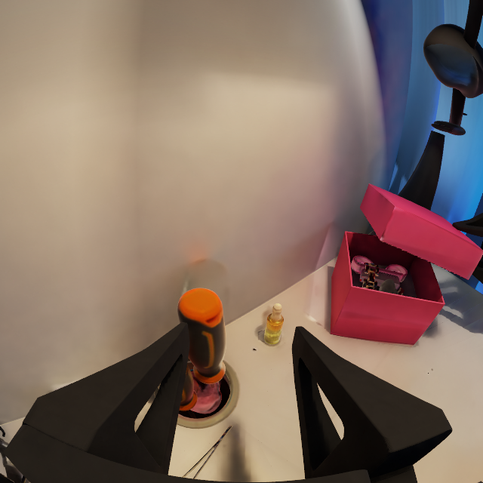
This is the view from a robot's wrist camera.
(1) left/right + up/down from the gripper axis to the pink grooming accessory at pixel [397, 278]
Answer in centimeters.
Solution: Right: 17.3 cm, down: 4.6 cm.
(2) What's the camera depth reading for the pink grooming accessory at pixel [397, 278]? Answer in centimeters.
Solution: 24.0 cm.
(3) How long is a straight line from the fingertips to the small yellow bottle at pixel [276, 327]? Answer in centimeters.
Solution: 11.2 cm.
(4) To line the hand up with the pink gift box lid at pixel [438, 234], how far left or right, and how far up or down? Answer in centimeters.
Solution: Right: 15.5 cm, up: 2.9 cm.
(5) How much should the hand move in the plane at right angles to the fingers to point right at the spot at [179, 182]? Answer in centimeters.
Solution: Left: 3.8 cm, up: 6.1 cm.
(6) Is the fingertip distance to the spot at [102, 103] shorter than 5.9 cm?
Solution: No.
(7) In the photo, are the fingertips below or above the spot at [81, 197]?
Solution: Below.
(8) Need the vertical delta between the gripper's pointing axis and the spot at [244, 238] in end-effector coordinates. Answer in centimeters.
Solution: Up: 0.9 cm.
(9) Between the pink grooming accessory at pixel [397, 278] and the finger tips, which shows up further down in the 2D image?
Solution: The finger tips.
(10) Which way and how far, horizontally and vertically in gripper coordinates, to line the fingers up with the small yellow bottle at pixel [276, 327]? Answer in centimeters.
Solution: Right: 3.0 cm, down: 6.8 cm.
